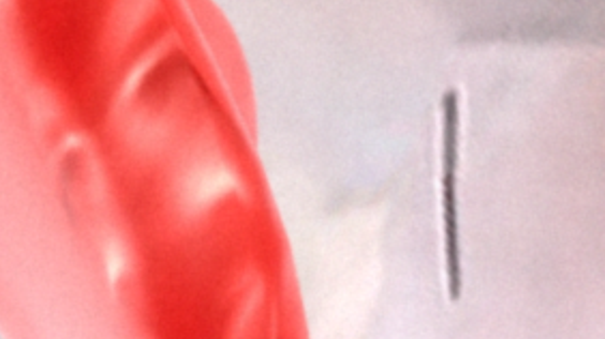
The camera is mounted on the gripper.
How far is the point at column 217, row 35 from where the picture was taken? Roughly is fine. 41 centimeters
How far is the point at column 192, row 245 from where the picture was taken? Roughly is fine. 12 centimeters
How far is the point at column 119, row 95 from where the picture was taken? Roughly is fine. 11 centimeters
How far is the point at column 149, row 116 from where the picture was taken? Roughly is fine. 11 centimeters
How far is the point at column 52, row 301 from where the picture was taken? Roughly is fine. 17 centimeters
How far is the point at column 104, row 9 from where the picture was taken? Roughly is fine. 11 centimeters
